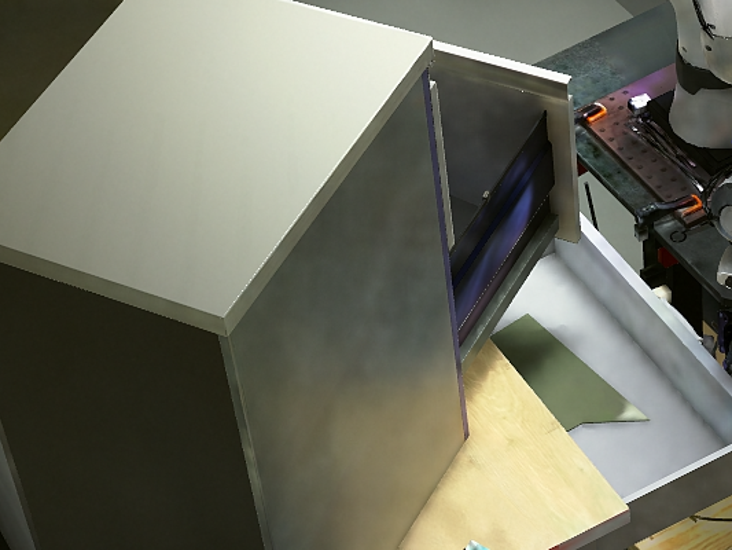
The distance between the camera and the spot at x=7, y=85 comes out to 3.62 m.
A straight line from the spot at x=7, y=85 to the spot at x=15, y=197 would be 0.93 m long.
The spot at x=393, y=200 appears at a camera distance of 2.86 m.
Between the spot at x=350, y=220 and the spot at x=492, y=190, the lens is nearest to the spot at x=350, y=220.
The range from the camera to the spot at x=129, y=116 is 2.79 m.
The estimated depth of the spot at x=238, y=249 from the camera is 2.62 m.
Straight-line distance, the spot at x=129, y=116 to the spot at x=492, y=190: 0.61 m.
